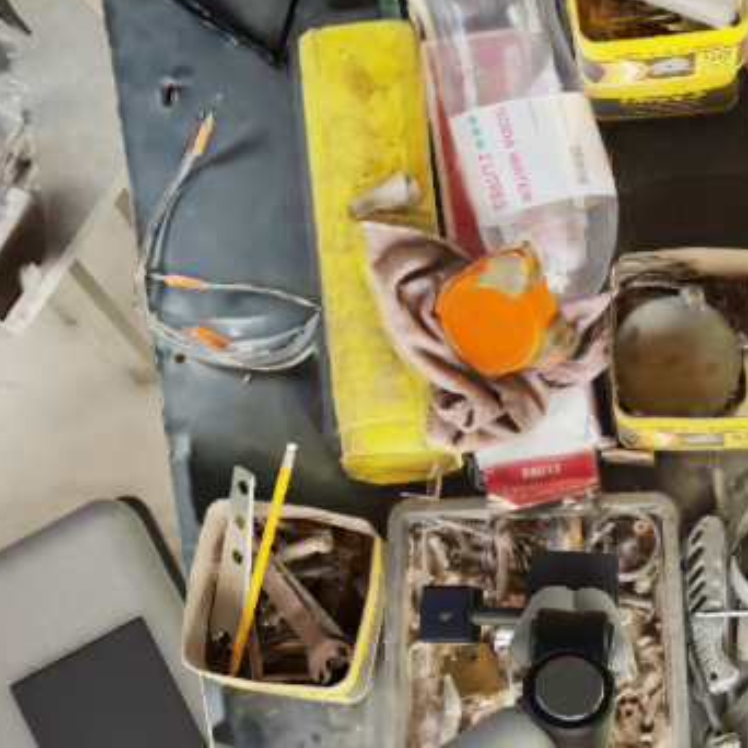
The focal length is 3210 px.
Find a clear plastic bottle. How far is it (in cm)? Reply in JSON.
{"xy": [545, 197], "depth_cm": 242.4}
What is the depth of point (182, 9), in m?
2.63
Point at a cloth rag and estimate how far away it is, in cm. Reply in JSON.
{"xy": [412, 256], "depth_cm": 245.5}
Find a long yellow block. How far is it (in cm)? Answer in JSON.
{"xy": [364, 60], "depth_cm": 251.4}
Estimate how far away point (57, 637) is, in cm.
322.7
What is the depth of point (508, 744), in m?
2.13
